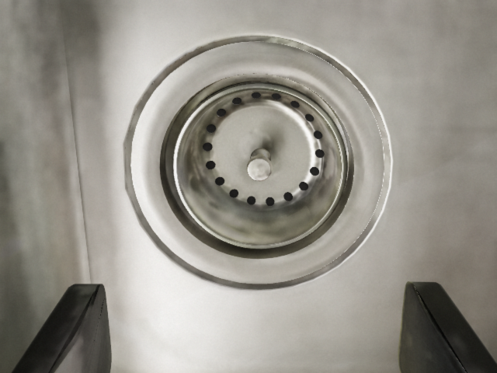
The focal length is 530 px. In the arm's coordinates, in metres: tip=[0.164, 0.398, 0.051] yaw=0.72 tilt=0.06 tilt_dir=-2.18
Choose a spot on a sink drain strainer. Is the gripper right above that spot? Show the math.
Sink drain strainer: at (249, 192)
Where the gripper would land: (267, 139)
Offset right in the image ~ -0.009 m
Offset up in the image ~ -0.028 m
Image right, in the arm's axes = (cos(yaw), sin(yaw)) = (cos(0.72), sin(0.72)) = (0.752, 0.659)
Image up, in the arm's axes = (-sin(yaw), cos(yaw)) = (-0.659, 0.752)
Move = offset right * image right + offset up * image up = -0.009 * (0.752, 0.659) + (-0.028) * (-0.659, 0.752) = (0.012, -0.027) m
Goal = tip + move = (0.164, 0.398) + (0.012, -0.027) = (0.176, 0.371) m
Distance to move = sqrt(0.012**2 + (-0.027)**2) = 0.030 m
Lined up (within 0.02 m)? 0.030 >= 0.02, so no
